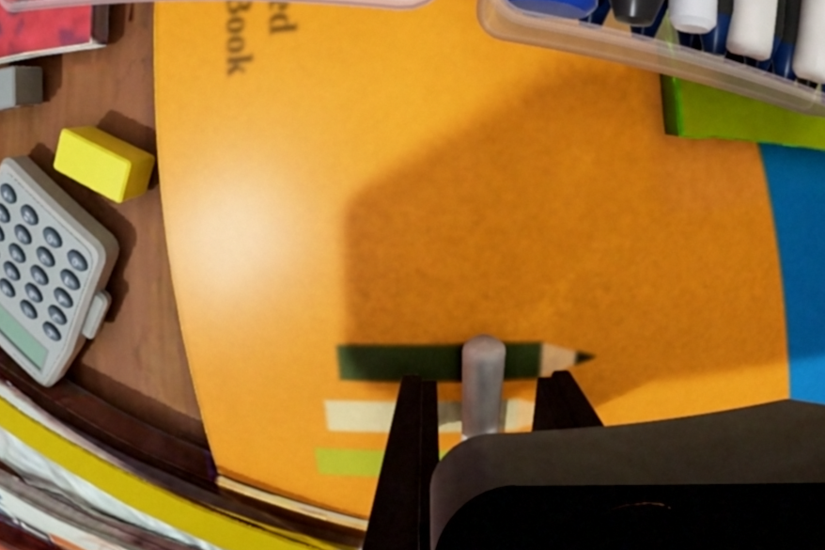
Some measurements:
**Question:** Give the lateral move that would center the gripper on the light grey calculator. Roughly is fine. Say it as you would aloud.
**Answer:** Left: ten centimetres.

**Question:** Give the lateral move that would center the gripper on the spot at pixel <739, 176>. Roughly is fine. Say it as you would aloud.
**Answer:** Right: six centimetres.

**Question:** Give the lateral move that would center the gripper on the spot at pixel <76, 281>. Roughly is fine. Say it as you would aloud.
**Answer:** Left: ten centimetres.

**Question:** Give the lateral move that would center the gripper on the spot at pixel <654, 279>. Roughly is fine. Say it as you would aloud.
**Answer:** Right: four centimetres.

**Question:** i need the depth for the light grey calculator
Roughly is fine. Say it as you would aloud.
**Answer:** Ten centimetres.

